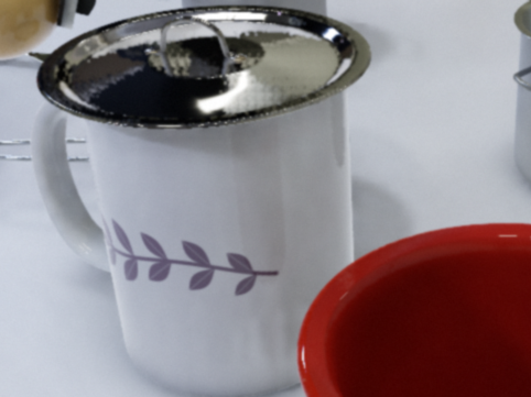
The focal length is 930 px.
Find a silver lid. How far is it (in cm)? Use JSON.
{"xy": [246, 74], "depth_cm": 26.7}
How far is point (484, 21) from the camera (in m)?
0.596
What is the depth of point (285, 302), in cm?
28.2
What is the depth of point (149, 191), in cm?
26.1
